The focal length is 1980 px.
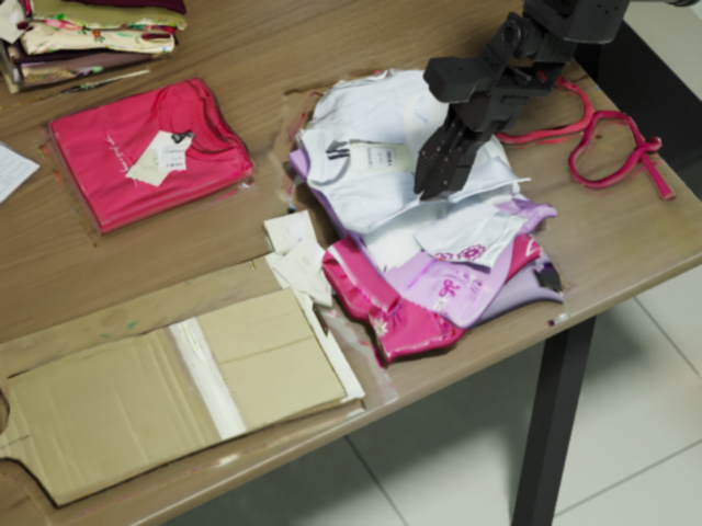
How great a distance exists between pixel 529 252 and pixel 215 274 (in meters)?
0.403

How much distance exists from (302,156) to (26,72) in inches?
15.67

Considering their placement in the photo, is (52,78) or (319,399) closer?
(319,399)

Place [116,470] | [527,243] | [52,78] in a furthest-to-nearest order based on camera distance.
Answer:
[52,78] > [527,243] > [116,470]

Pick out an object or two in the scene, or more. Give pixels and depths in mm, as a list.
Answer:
- hot-pink garment [414, 331]: 2440 mm
- bagged pink shirt [111, 149]: 2642 mm
- brown cardboard sheet [105, 326]: 2487 mm
- tan cardboard sheet [173, 369]: 2441 mm
- folded garment [80, 65]: 2707 mm

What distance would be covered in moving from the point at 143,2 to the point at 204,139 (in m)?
0.210

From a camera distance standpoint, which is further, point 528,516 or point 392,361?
point 528,516

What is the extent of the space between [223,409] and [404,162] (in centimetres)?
42.0

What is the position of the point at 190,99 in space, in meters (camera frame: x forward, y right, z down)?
(2.700, -0.219, -0.224)

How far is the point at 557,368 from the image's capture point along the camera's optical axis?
9.232ft

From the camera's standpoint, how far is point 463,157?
2348mm

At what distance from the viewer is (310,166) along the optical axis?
256.7cm

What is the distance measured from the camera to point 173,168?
103.25 inches

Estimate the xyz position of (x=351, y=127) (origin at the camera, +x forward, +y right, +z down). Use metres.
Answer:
(2.604, 0.001, -0.178)

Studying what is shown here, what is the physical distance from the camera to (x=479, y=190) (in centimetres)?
249.0

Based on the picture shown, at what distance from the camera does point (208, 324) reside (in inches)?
97.83

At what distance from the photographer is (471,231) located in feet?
8.222

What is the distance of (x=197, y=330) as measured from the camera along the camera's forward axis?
2.479 metres
